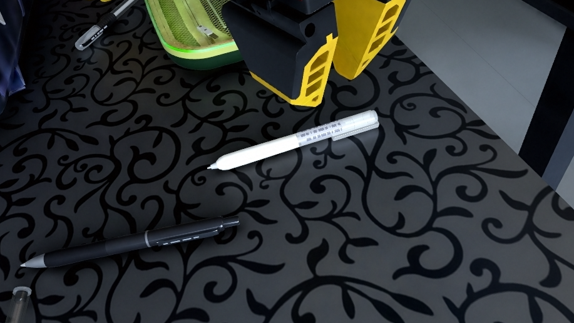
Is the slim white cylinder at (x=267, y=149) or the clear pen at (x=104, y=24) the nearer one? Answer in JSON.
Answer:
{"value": "slim white cylinder"}
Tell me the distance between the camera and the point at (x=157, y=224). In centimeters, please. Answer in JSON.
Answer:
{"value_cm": 32.1}
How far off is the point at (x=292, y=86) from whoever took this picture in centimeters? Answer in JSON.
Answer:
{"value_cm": 21.0}
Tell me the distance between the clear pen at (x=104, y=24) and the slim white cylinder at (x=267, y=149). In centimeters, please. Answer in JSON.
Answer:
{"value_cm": 29.8}
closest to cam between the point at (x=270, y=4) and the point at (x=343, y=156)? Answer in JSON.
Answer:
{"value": "point at (x=270, y=4)"}
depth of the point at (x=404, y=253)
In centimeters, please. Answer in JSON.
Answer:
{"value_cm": 28.0}
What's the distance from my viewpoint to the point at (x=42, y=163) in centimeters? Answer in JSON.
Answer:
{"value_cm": 38.0}
